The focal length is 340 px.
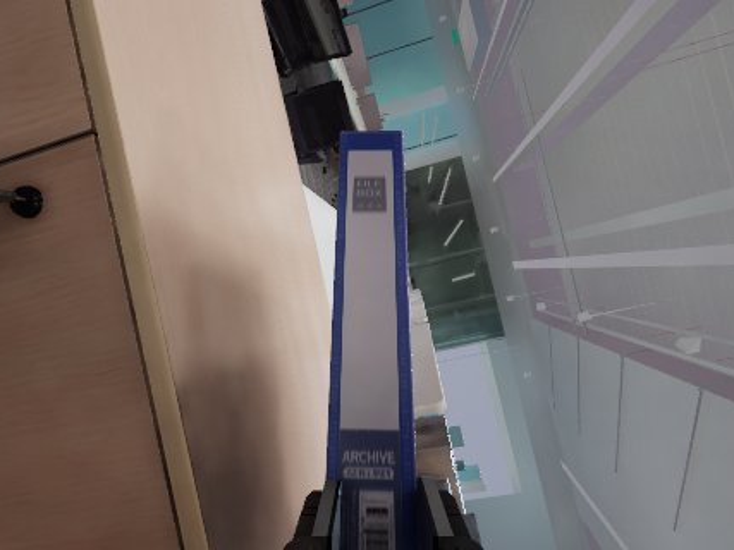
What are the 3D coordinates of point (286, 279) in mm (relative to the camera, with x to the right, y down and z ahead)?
(-110, 6, 452)

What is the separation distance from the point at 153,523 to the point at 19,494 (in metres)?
0.105

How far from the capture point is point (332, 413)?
148mm

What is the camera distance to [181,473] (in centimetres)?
22.2

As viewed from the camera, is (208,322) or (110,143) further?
(208,322)

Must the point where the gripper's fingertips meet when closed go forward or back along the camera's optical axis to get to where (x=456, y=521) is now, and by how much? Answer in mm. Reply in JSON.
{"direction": "back", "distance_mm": 18}

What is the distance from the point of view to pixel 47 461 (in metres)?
0.236

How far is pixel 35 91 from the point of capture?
23.6cm

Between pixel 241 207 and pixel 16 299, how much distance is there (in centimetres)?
19.6

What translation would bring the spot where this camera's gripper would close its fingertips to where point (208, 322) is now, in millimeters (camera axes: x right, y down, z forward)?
(-133, -58, 134)

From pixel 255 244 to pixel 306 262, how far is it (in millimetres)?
172

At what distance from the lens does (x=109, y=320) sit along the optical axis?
228 millimetres

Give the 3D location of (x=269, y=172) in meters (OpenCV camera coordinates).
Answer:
(-0.142, -0.145, 0.480)

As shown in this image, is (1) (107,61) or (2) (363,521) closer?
(2) (363,521)

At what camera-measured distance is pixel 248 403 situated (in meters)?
0.300

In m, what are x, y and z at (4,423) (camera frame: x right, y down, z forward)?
(-0.259, 0.106, 0.241)

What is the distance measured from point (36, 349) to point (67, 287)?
5.0 centimetres

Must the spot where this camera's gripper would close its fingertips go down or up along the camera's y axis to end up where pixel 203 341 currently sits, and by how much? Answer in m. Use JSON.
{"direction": "up", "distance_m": 0.045}

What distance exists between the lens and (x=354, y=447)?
0.143 m

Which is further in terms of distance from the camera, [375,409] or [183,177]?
[183,177]

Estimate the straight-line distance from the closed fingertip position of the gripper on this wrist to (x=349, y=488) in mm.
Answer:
15

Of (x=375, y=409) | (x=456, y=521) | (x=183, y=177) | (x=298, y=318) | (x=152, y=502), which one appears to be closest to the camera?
(x=456, y=521)

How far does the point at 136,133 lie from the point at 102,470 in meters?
0.234

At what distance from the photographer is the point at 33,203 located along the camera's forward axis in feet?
0.758

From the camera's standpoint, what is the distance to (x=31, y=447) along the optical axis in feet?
0.779

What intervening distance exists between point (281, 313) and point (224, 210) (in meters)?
0.139

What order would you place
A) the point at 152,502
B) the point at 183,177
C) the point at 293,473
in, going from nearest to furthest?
the point at 152,502
the point at 183,177
the point at 293,473
